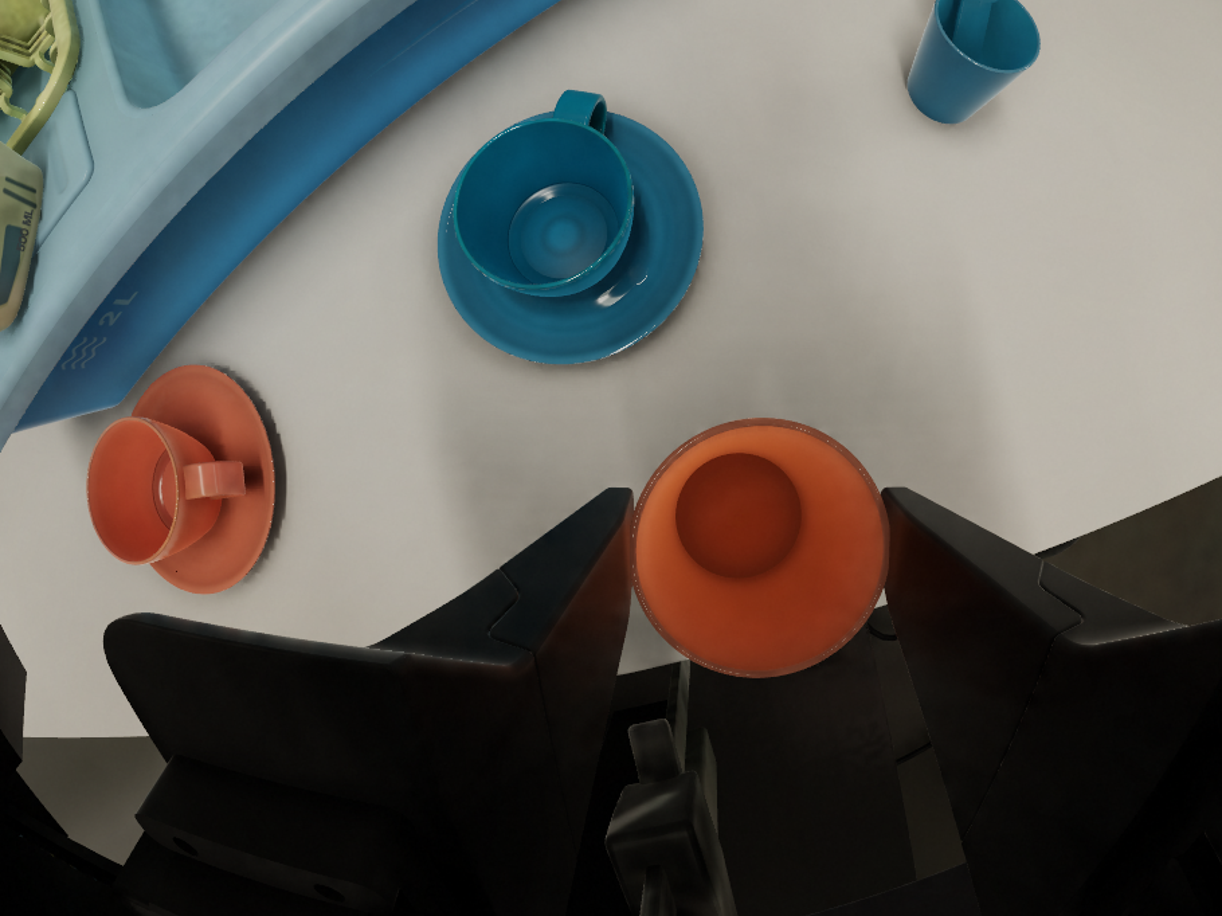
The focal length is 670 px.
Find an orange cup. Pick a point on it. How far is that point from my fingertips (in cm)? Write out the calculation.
Where the fingertips would meet: at (747, 518), depth ≈ 11.0 cm
Orange cup: at (737, 547), depth ≈ 15.2 cm
Ahead = object depth − fingertip depth = 15.2 − 11.0 = 4.2 cm
Right of the fingertips ≈ 0.2 cm
Down from the fingertips ≈ 1.3 cm
Straight-line distance = √(ahead² + right² + down²) = √(4.2² + 0.2² + 1.3²) = 4.4 cm
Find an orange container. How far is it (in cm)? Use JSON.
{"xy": [132, 504], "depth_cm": 22.1}
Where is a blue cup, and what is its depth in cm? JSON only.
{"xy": [951, 93], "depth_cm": 21.4}
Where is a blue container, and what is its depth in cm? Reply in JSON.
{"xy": [544, 177], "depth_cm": 23.0}
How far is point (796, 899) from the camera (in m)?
0.677
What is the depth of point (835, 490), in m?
0.121
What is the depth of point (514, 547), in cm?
24.0
